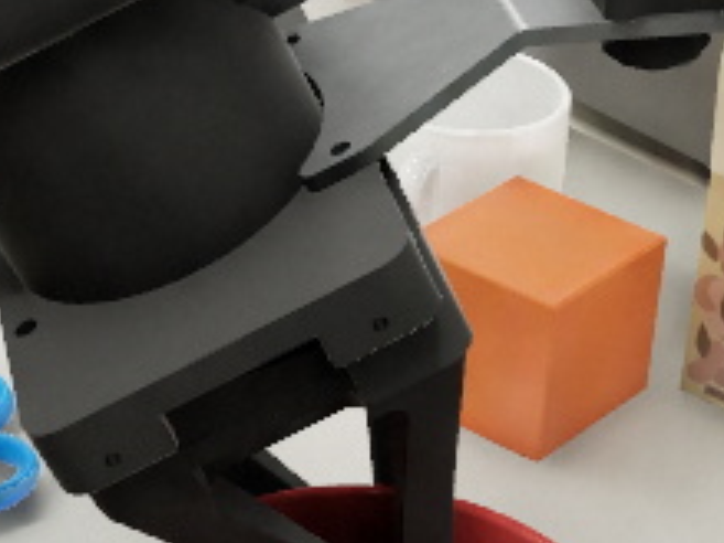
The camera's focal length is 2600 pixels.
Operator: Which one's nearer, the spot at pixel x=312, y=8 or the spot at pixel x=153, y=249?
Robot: The spot at pixel x=153, y=249.
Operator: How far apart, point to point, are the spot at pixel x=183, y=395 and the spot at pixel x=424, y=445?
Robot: 6.5 cm.
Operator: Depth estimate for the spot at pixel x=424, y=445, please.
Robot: 44.0 cm.
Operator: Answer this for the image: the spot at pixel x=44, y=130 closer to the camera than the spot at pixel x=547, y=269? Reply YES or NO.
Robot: YES.
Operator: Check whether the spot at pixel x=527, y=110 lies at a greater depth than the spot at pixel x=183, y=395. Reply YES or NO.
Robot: YES.
